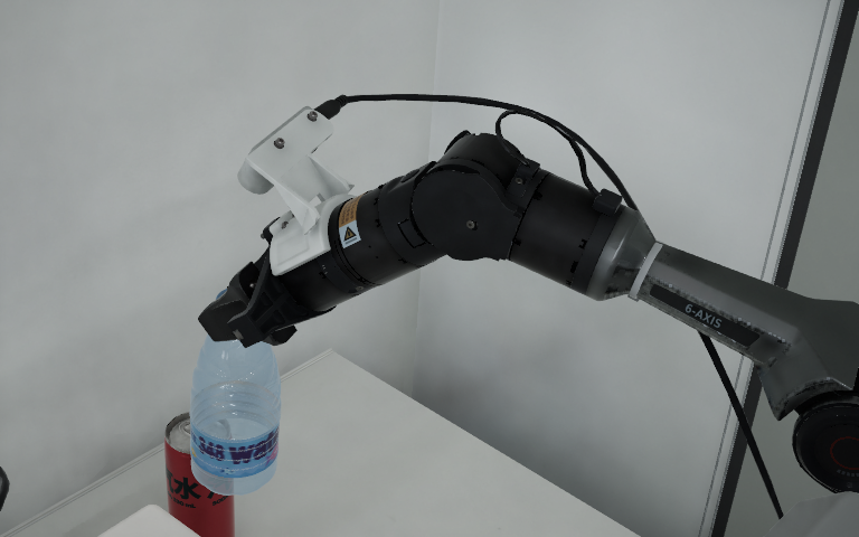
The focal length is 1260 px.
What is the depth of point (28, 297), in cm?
105.4
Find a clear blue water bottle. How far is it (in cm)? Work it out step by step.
Location: (245, 408)
Edge pixels: (189, 412), (279, 419)
Span in pixels = √((279 − 189)² + (419 − 412)²) = 90 px
Physical span ≈ 6.5 cm
Depth = focal length × physical span / span in pixels = 1260 × 6.5 / 90 = 91.0 cm
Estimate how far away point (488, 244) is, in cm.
72.0
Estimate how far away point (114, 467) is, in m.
1.221
